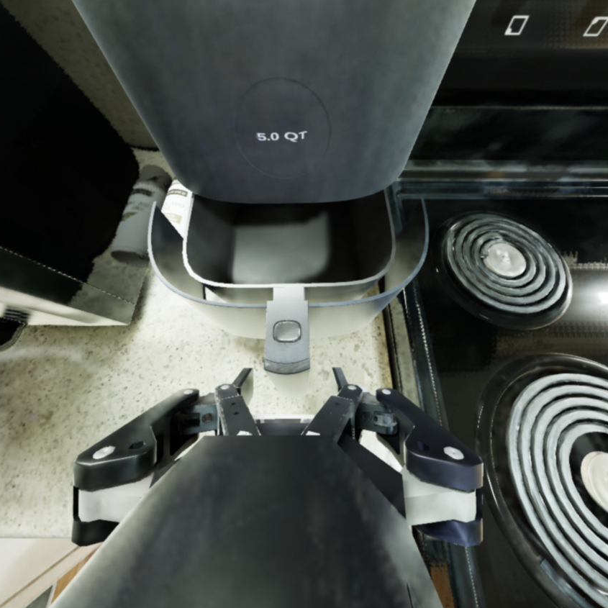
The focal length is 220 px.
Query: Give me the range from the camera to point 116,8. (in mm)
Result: About 93 mm from the camera.
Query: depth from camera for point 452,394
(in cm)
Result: The camera is 25.4 cm from point 452,394.
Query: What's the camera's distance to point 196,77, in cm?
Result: I'd estimate 11.3 cm.
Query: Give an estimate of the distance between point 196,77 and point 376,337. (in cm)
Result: I get 31.7 cm.
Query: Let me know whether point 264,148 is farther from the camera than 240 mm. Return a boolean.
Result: false
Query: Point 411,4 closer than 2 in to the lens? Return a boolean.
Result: false
